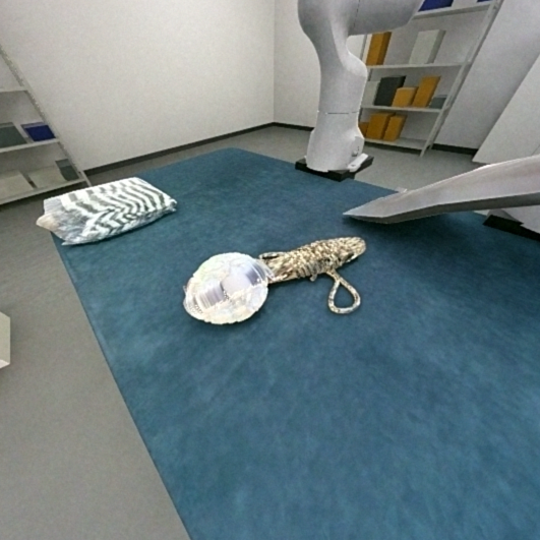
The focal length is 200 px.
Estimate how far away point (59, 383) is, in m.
0.925
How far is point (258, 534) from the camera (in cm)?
15.3
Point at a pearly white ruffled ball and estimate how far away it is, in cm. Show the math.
Pixel: (234, 289)
Edges: (202, 319), (253, 259)
Apparent span = √((253 - 202)² + (319 - 259)²) = 79 px
Physical span ≈ 9.7 cm
Depth = focal length × physical span / apparent span = 200 × 9.7 / 79 = 24.6 cm
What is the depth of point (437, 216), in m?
0.453
